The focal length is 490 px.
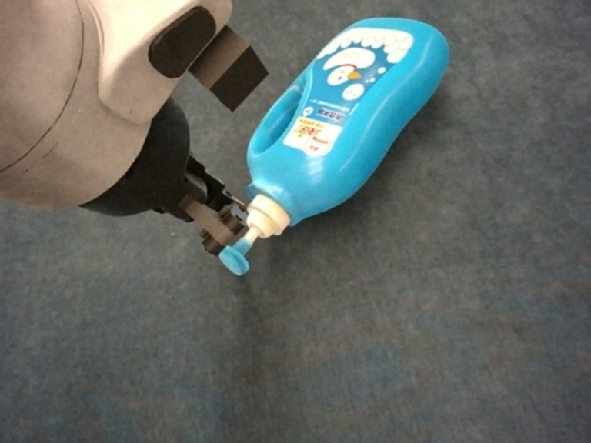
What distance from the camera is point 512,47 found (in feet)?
1.819

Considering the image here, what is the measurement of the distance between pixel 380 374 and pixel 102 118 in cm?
30.4

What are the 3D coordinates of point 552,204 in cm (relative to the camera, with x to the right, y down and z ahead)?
(23.5, -1.6, 45.2)

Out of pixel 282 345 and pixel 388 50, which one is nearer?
pixel 282 345

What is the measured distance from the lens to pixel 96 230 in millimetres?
512

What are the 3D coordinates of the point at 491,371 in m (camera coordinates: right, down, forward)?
(0.154, 0.118, 0.388)

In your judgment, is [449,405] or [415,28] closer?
[449,405]

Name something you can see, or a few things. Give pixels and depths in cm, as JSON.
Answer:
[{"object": "blue detergent bottle", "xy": [358, 64], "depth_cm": 46.3}]

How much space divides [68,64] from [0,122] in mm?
29

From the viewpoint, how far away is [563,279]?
16.38 inches

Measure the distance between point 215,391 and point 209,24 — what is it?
1.011 ft

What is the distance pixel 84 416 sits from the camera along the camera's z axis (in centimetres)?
41.7

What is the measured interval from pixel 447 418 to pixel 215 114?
39.5cm

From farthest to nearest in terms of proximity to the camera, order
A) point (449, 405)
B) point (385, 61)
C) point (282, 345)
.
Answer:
1. point (385, 61)
2. point (282, 345)
3. point (449, 405)

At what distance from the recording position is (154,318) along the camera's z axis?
1.486 ft

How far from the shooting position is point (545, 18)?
56.9cm

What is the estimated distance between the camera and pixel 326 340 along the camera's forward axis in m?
0.420

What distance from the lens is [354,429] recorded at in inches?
15.03
